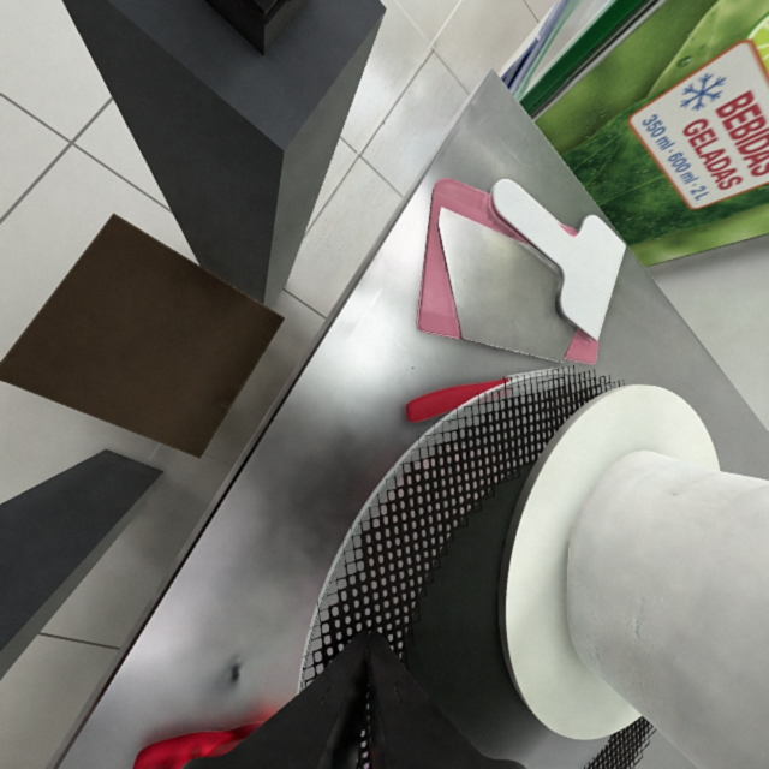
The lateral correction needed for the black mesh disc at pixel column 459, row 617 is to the right.
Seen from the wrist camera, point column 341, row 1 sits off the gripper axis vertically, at 368 millimetres up.
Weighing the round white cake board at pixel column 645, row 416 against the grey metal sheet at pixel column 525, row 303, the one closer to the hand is the round white cake board.
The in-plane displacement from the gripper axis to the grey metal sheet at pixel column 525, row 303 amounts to 133 millimetres right and 181 millimetres up.
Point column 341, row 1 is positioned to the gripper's left.
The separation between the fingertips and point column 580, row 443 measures 139 millimetres.
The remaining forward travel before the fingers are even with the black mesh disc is 20 millimetres.
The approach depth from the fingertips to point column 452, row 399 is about 115 millimetres.
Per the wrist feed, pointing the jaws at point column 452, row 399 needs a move up.
